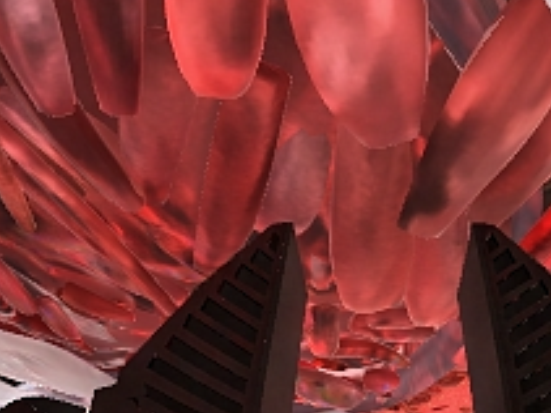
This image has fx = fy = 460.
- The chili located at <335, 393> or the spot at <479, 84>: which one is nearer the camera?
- the spot at <479, 84>
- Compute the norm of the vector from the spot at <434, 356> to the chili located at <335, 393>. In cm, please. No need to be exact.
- approx. 5 cm
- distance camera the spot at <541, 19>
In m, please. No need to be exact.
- approx. 0.06 m
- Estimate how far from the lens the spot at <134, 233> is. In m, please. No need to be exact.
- approx. 0.14 m
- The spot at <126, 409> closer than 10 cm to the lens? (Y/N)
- Y
